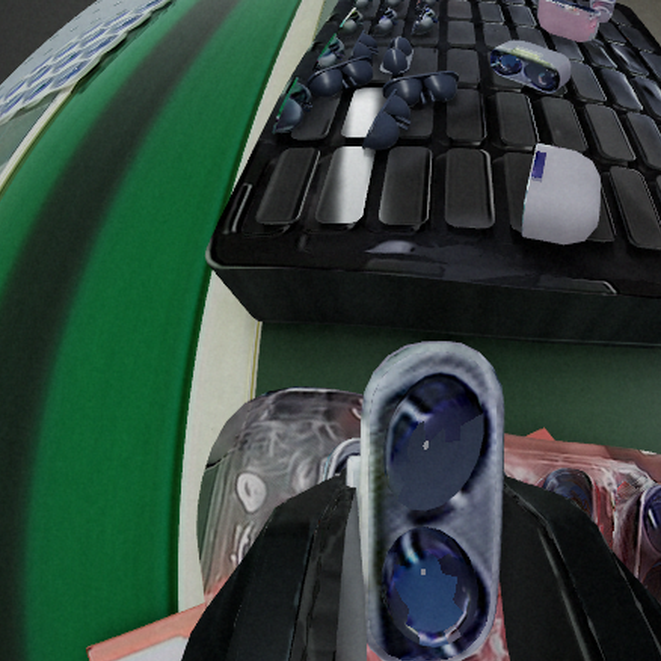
> How far are the tips of the gripper jaws from the slate blue double cup @ x=393, y=61? Answer in centimetres.
29.1 centimeters
